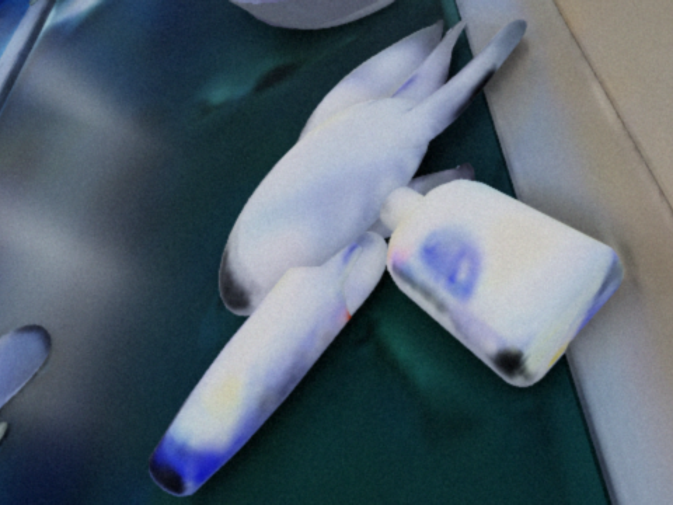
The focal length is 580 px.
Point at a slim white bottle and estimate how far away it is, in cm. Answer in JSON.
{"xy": [310, 327], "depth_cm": 16.1}
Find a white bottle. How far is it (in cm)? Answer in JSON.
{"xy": [457, 274], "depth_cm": 14.2}
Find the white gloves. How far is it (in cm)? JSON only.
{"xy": [369, 117], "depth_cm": 19.4}
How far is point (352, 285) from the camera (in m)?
0.169
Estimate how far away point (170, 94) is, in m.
0.339
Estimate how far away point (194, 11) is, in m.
0.390
